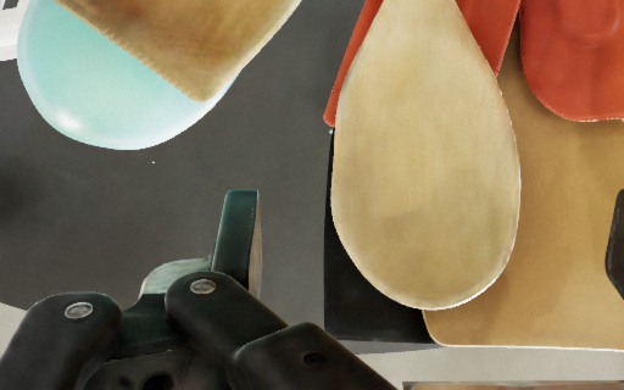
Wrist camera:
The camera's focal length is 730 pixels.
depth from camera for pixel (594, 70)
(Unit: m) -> 0.246 metres
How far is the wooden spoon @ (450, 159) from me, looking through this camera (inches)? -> 9.1 inches
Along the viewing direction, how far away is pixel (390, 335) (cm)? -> 23.4 centimetres
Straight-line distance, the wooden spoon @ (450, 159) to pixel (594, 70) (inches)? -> 2.4 inches
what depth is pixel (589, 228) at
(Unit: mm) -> 252 millimetres
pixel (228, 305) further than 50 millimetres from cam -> yes
